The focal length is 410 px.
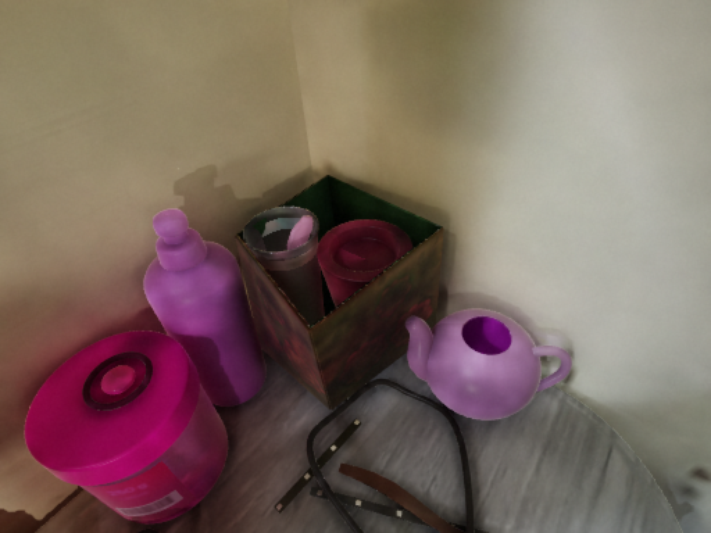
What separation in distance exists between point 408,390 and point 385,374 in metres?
0.03

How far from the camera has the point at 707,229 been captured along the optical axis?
22.0 cm

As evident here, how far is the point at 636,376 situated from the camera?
30.2 centimetres

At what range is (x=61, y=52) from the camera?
203 millimetres

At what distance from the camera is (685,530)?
1.199ft

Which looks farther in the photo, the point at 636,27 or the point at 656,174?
the point at 656,174

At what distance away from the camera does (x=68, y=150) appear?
22.2 centimetres

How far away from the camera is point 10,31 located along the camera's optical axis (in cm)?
18.5

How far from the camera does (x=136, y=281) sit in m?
0.28

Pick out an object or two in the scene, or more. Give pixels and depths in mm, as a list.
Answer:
- pink lidded jar (171, 471): 250 mm
- black power cord (335, 415): 309 mm
- purple bottle (227, 362): 304 mm
- purple toy teapot (463, 369): 293 mm
- long red brown strip (438, 522): 270 mm

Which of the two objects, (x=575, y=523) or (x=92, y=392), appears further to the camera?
(x=575, y=523)

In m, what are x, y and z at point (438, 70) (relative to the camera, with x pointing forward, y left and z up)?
(0.258, -0.052, 0.123)

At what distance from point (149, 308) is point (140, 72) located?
0.521ft

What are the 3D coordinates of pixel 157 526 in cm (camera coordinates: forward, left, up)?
(28.2, 13.5, -17.8)

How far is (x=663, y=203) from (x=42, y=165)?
33.2cm

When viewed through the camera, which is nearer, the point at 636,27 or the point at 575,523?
the point at 636,27

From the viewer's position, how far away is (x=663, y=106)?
7.90 inches

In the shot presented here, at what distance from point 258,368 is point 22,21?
0.26 m
